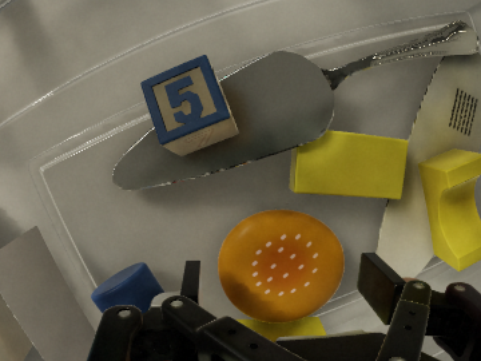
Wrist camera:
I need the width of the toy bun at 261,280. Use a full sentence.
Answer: The breadth of the toy bun at 261,280 is about 6.8 cm.
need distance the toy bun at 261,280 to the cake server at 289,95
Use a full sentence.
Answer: distance from the toy bun at 261,280 to the cake server at 289,95 is roughly 9.3 cm
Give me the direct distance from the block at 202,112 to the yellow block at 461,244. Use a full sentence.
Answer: The 3D distance between the block at 202,112 and the yellow block at 461,244 comes to 15.5 cm.
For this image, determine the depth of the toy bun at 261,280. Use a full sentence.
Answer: In camera coordinates, the toy bun at 261,280 has a depth of 17.1 cm.
